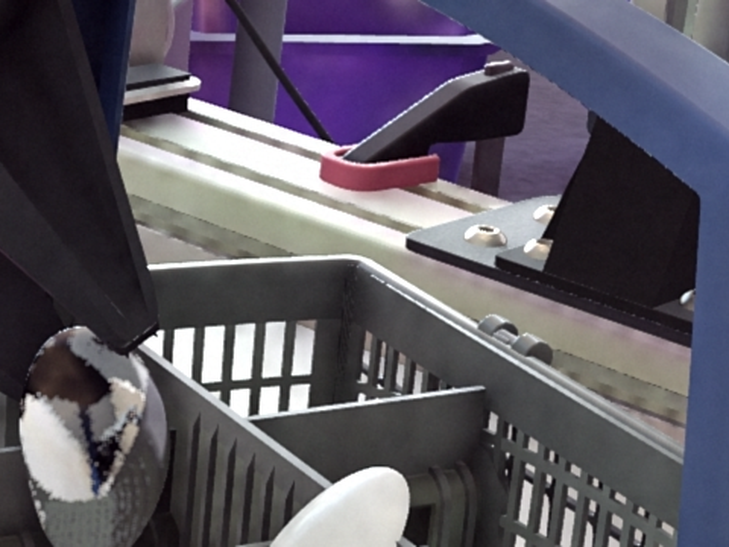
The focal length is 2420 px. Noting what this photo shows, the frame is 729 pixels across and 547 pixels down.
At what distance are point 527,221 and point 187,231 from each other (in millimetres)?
131

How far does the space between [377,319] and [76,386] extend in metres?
0.099

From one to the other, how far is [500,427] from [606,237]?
11.22 inches

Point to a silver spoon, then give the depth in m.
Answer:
(88, 418), 0.436 m

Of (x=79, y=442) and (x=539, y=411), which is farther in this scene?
(x=539, y=411)

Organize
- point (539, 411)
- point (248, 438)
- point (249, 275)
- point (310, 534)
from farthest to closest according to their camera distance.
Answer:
point (249, 275) > point (539, 411) > point (248, 438) > point (310, 534)

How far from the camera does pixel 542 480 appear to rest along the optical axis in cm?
47.3

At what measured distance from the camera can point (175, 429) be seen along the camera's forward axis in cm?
45.0

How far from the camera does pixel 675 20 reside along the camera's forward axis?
0.760 m

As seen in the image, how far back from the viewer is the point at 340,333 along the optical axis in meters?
0.532

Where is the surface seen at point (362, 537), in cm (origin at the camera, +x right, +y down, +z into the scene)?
(0.0, 4.2, 38.8)

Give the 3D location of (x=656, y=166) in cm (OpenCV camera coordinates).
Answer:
(9.1, -3.3, 75.4)

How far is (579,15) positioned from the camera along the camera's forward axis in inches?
12.93

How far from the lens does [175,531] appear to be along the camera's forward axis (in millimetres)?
452

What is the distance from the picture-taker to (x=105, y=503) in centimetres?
43.4

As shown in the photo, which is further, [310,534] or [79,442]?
[79,442]

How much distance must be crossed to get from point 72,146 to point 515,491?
0.373 feet

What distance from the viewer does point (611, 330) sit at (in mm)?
757
